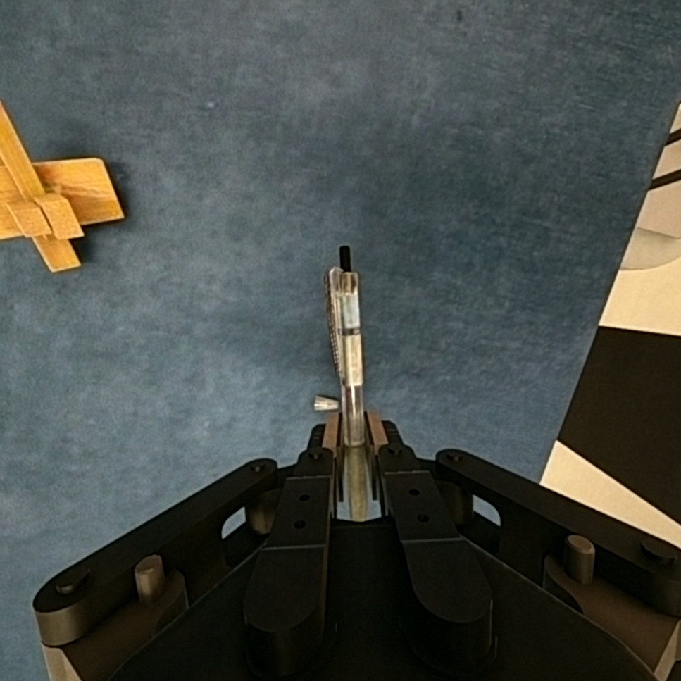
Depth reading at the surface at (213, 541)? In mm, please.
=> 83
depth of the wooden cross shaped puzzle at (55, 196)
In mm, please.
=> 153
Find the distance between the surface at (530, 453) and the camera. In mm, please.
=> 215
In terms of distance from the camera, by what margin does the surface at (108, 511) exceed the surface at (61, 71)? In mm, please.
=> 40
How much distance separates the camera from the surface at (148, 362)? In mm, please.
=> 207
What's the distance to the surface at (656, 447) from the camera position? In mm, please.
=> 262
